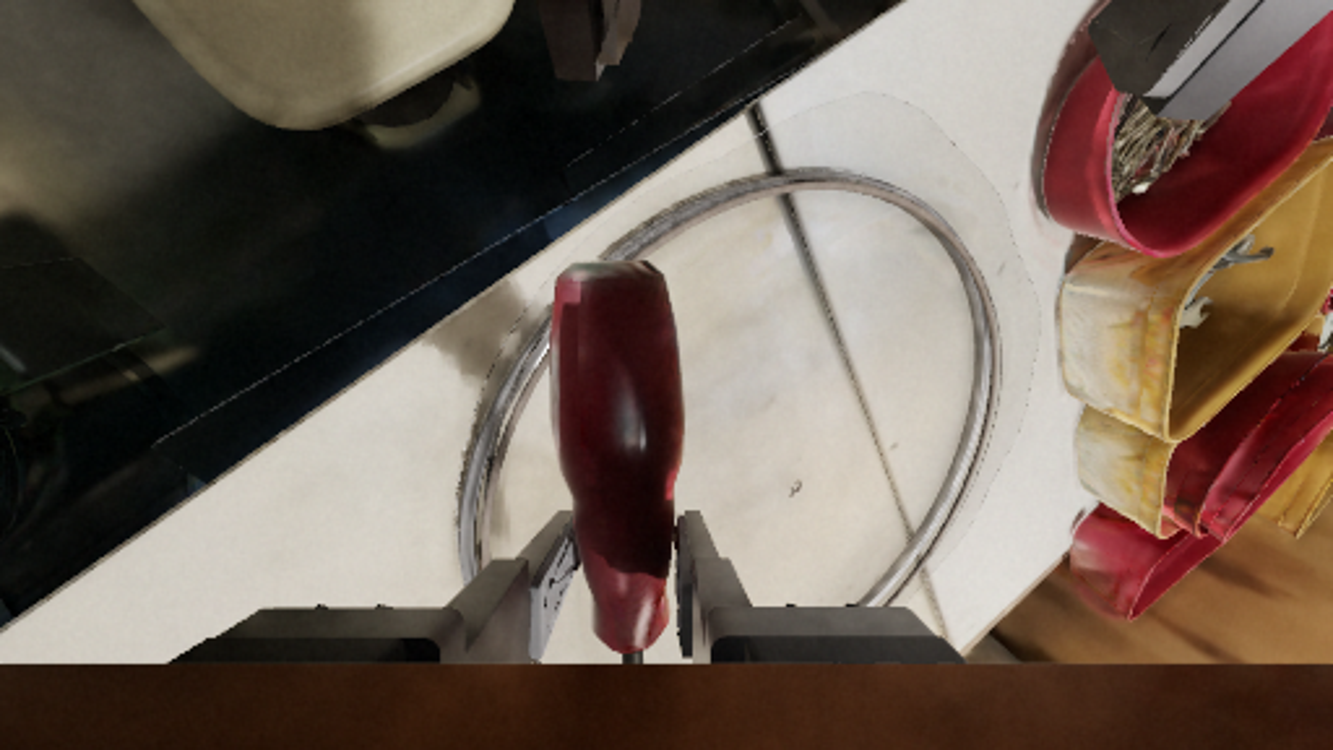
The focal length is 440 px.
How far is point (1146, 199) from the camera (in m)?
0.327
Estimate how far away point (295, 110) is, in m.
0.402
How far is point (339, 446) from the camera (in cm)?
19.1
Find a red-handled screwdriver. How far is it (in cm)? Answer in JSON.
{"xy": [623, 524], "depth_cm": 9.6}
